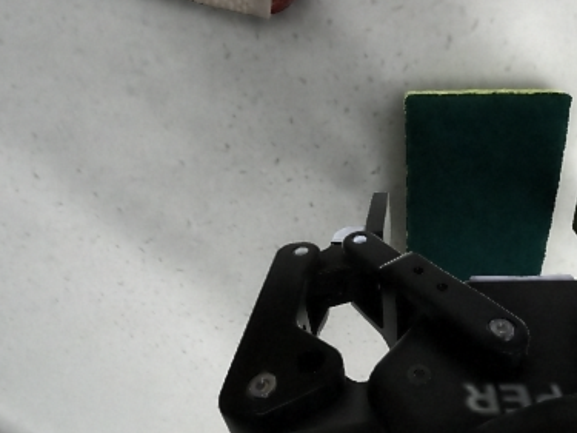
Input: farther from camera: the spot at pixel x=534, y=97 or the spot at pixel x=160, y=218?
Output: spot at pixel x=160, y=218
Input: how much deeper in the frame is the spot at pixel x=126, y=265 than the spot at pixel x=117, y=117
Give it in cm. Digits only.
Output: 4.5
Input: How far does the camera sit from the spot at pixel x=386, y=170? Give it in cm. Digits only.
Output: 16.9
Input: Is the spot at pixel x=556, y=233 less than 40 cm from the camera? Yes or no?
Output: yes
